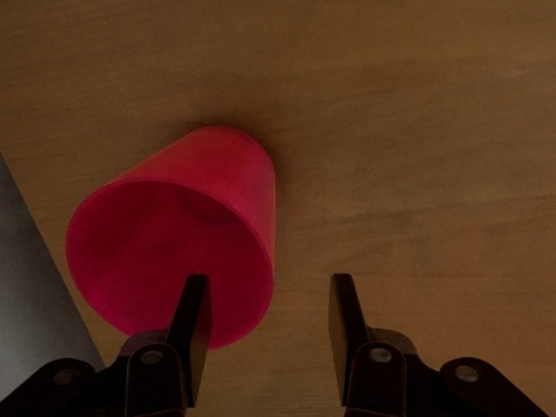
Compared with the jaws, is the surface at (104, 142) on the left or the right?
Left
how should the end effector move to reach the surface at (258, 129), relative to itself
Left by 0.3 in, up by 1.4 in, forward by 3.6 in
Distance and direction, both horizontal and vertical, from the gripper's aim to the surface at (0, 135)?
Left by 5.7 in, up by 1.1 in
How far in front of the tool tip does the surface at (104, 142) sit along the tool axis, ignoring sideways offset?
4.0 in
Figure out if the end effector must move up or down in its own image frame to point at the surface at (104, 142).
Up
